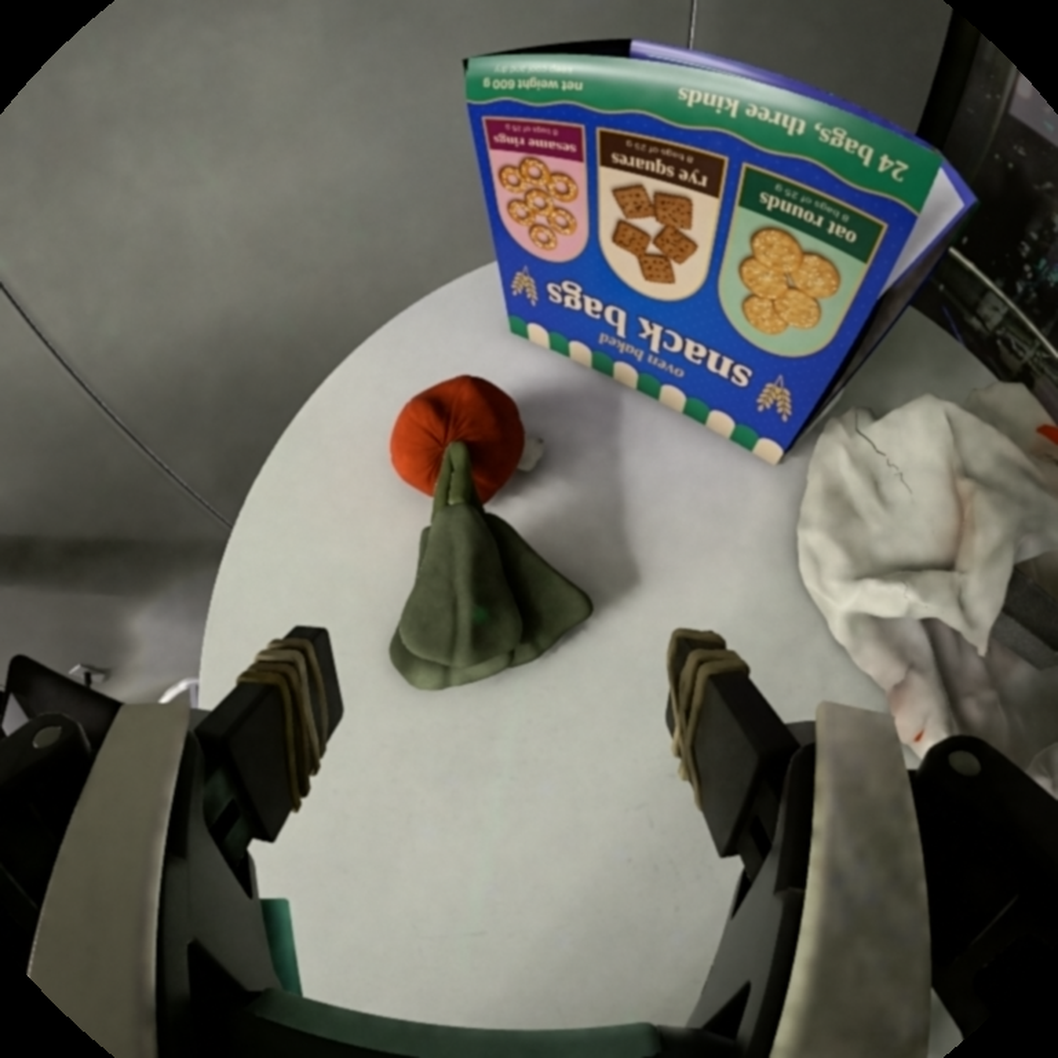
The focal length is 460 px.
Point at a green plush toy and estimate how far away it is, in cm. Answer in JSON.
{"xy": [469, 630], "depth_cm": 21.1}
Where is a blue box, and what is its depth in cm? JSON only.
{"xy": [768, 212], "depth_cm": 15.4}
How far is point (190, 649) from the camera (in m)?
1.040
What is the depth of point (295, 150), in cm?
35.8
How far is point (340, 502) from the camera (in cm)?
29.4
